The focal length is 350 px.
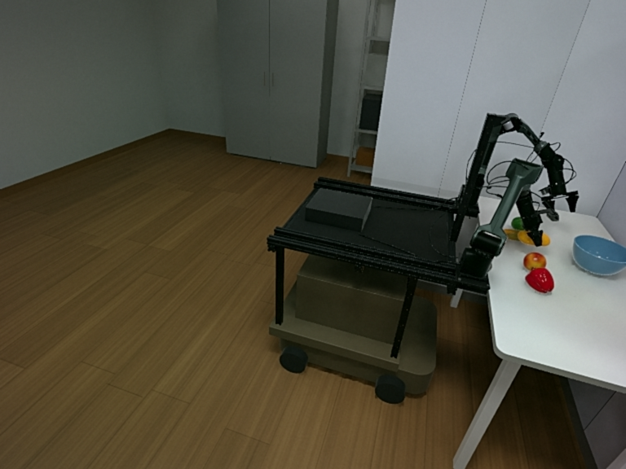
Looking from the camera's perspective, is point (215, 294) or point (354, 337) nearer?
point (354, 337)

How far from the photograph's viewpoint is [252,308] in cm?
220.4

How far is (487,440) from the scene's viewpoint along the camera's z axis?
1575 mm

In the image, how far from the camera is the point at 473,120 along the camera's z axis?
1848 mm

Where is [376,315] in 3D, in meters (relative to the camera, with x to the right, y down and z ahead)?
(0.294, 0.373, 1.632)

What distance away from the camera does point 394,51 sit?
5.953 feet

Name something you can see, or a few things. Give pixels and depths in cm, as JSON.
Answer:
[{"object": "dark box", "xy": [354, 220], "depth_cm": 151.8}, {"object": "blue bowl", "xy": [587, 256], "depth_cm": 136.9}, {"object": "red bell pepper", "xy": [543, 275], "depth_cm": 127.0}]

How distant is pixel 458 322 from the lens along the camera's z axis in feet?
7.235

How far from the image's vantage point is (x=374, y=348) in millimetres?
1665

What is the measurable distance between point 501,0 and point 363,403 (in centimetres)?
194.8

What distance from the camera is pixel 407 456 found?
1.499m

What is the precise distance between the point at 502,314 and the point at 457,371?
852 millimetres

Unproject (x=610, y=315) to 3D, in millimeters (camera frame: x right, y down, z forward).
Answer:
(1016, 277, 1210)

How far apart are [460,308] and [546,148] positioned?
3.830 ft

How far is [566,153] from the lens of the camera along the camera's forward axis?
1783 millimetres

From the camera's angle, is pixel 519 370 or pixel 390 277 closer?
pixel 390 277

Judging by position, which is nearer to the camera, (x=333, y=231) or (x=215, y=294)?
(x=333, y=231)

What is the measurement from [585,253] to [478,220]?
48.7 cm
